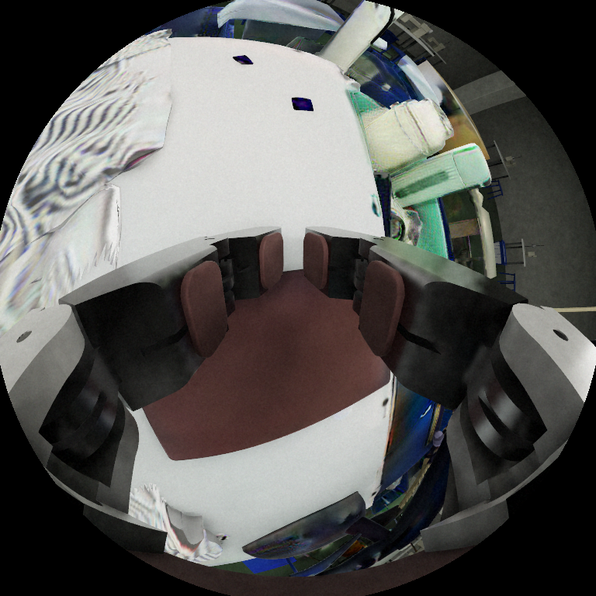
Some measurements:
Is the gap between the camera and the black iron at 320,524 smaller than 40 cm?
yes
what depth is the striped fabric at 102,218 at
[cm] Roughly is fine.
10
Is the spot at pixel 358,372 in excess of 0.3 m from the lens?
no
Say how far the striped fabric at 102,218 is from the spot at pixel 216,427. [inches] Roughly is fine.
7
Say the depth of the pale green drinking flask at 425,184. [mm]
294
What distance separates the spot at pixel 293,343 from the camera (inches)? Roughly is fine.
6
